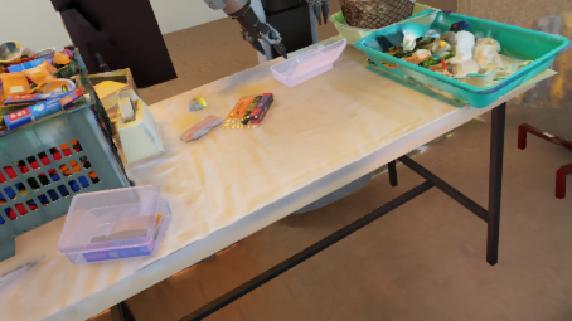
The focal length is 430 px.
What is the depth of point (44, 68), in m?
0.870
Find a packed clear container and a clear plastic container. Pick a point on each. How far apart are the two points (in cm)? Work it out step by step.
Packed clear container: pixel (116, 223), depth ≈ 72.0 cm
Clear plastic container: pixel (301, 68), depth ≈ 111.5 cm
Offset in the image plane ≈ 41.7 cm
Depth offset = 111.5 − 72.0 = 39.5 cm
Distance = √(offset in the image plane² + depth offset²) = √(41.7² + 39.5²) = 57.4 cm
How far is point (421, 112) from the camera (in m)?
0.967
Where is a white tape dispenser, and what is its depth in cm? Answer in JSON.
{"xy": [135, 144], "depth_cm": 97.5}
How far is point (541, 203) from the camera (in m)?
1.595
